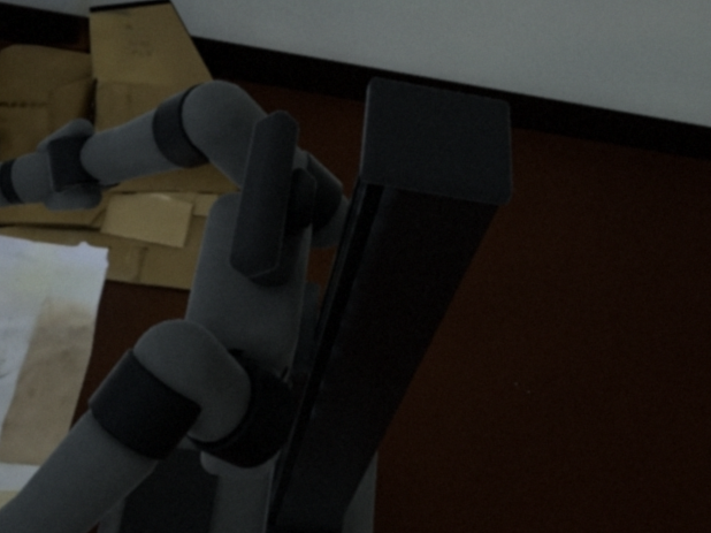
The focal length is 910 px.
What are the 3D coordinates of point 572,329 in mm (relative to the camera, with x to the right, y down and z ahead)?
(520, 151, 2185)

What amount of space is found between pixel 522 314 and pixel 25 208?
1.190 metres

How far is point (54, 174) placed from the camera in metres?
1.149

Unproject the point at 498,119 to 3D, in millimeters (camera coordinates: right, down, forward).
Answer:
(126, -129, 791)

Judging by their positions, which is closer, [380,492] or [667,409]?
[380,492]

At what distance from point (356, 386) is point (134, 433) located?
336 mm

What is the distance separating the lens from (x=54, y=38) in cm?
235.7

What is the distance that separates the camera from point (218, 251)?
3.129 feet

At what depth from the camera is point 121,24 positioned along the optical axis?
2118 mm

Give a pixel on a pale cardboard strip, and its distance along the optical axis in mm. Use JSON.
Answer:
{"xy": [150, 216], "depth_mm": 2139}

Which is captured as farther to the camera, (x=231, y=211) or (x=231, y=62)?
(x=231, y=62)

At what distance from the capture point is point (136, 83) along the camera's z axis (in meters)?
2.091

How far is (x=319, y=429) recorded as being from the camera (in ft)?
3.843

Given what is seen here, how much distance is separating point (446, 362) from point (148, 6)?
1093mm

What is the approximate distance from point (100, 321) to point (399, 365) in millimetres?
1145

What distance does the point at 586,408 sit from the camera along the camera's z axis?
6.809 feet

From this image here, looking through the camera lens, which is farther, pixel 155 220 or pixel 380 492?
pixel 155 220

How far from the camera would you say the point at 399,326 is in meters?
0.943
